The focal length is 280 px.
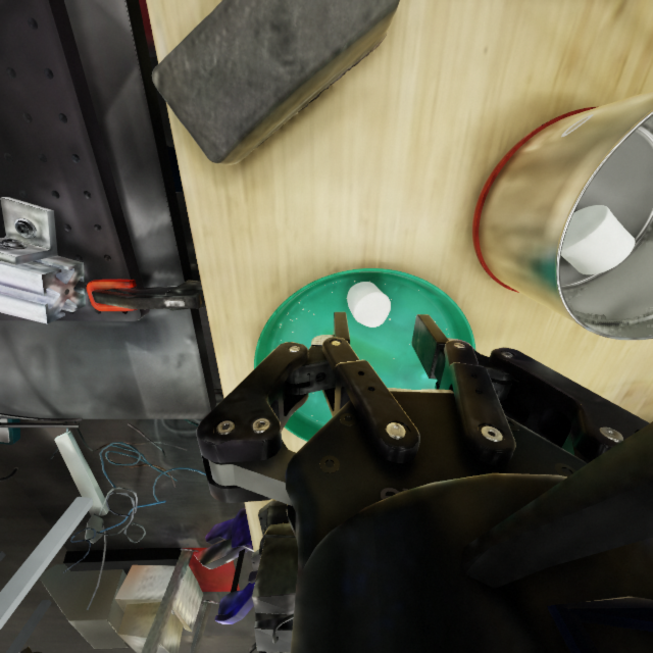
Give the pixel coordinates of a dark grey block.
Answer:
(244,54)

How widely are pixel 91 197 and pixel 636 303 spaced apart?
38.8 cm

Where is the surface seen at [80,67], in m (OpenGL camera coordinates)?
(-0.176, 0.185, -0.200)

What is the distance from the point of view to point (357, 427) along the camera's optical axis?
84 millimetres

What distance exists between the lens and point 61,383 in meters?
0.319

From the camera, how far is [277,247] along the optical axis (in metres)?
0.211

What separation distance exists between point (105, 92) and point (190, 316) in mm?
184

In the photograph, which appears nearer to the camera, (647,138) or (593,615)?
(593,615)

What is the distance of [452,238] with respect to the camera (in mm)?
208

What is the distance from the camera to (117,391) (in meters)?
0.325

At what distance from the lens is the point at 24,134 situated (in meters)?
0.206

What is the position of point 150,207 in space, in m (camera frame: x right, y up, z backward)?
(-0.153, 0.103, -0.243)

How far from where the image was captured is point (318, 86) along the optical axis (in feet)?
0.520

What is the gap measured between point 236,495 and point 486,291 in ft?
0.741

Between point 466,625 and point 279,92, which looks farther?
point 279,92

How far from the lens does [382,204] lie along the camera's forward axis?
0.198 m

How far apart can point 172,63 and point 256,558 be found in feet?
1.726

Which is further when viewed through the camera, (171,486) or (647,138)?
(171,486)
